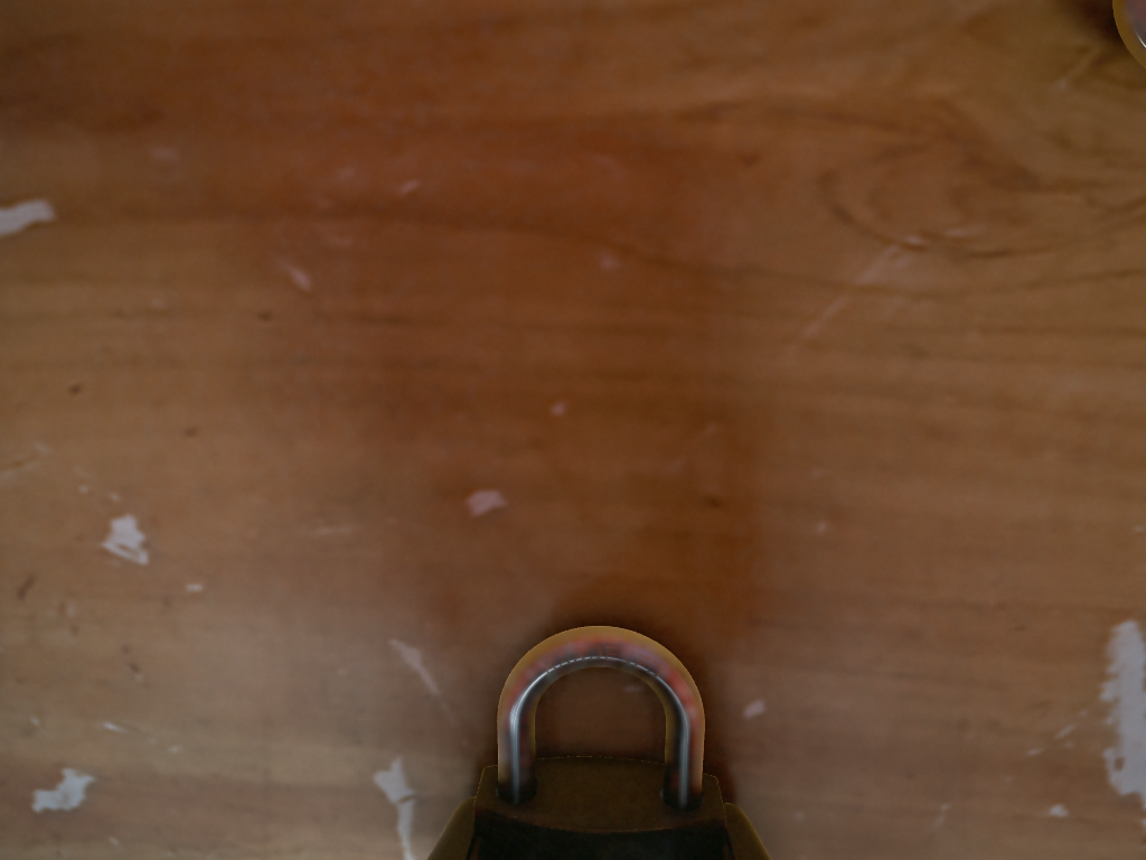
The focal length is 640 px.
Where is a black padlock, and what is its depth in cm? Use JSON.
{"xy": [582, 788], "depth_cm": 8.4}
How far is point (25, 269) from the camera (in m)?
0.080
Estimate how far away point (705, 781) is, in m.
0.085
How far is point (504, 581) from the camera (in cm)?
8.6
